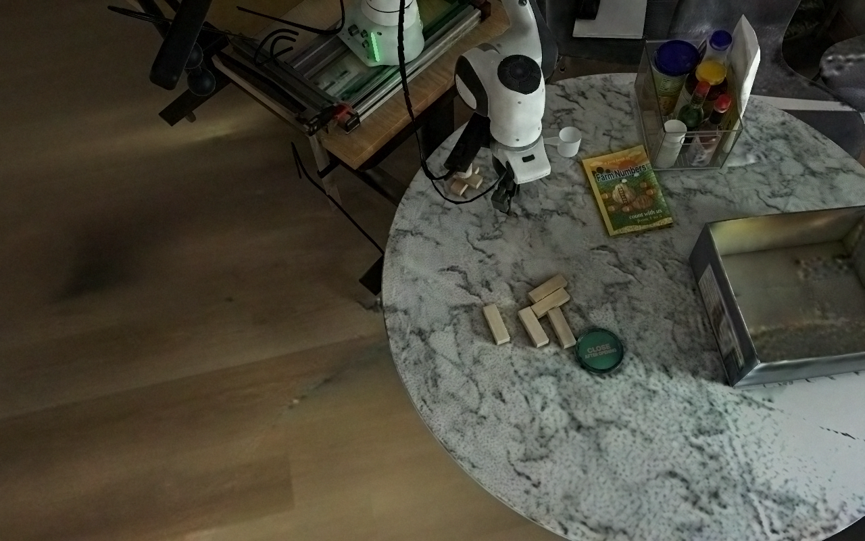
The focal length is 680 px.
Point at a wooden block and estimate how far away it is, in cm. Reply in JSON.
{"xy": [560, 283], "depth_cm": 128.6}
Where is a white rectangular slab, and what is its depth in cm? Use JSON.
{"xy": [615, 26], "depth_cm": 201.9}
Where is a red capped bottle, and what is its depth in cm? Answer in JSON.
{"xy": [690, 120], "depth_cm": 134.2}
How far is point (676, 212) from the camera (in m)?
1.368
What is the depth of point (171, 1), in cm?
152.4
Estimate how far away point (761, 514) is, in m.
1.084
